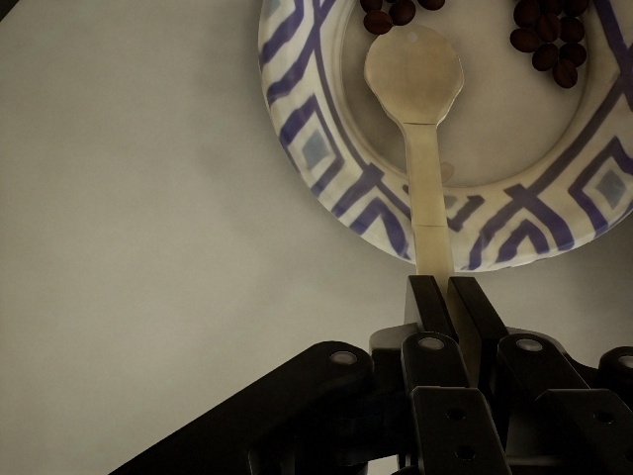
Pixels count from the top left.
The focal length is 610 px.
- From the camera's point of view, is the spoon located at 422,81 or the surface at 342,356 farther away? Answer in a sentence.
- Of the surface at 342,356 and the spoon located at 422,81, the more remote from the camera is the spoon located at 422,81.
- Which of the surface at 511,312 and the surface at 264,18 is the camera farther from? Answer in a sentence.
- From the camera's viewpoint, the farther of the surface at 511,312 and the surface at 264,18 is the surface at 511,312.
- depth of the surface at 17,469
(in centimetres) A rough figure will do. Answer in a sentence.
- The distance from the camera to the surface at 17,469 comes out to 25 cm.
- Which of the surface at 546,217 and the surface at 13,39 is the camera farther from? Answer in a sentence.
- Of the surface at 546,217 and the surface at 13,39, the more distant from the viewpoint is the surface at 13,39.
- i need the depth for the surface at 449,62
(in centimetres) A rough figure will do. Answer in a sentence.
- From the look of it, the surface at 449,62 is 23 cm from the camera.
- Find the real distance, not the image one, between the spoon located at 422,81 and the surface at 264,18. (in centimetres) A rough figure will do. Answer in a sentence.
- Measured point to point, the spoon located at 422,81 and the surface at 264,18 are 7 cm apart.
